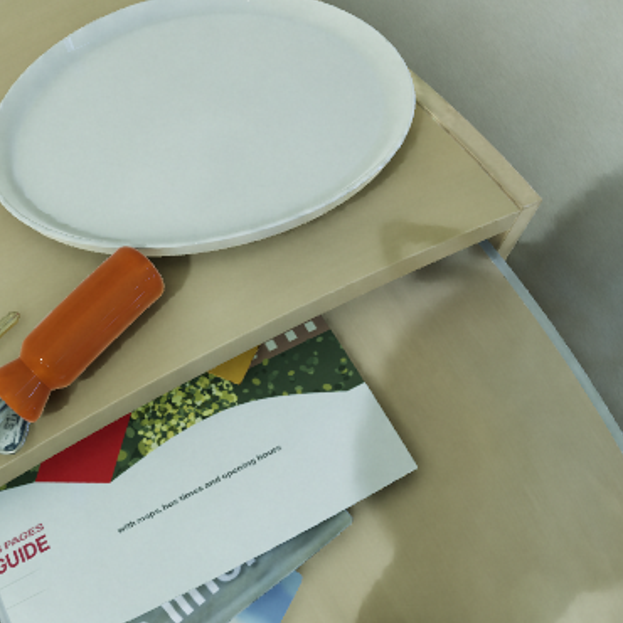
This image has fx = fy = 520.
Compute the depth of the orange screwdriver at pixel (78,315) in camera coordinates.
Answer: 0.203 m.
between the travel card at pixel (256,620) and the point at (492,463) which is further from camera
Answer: I think the point at (492,463).
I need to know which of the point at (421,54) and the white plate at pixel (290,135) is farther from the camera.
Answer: The point at (421,54) is the more distant one.
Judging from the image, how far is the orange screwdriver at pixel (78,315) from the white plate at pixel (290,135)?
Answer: Best guess: 0.158 m.
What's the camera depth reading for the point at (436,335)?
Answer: Looks like 0.278 m.
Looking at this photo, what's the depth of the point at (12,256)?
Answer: It's roughly 0.254 m from the lens.
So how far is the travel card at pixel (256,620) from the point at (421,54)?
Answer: Around 0.481 m, point to point.
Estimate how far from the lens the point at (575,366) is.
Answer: It's roughly 0.276 m from the lens.
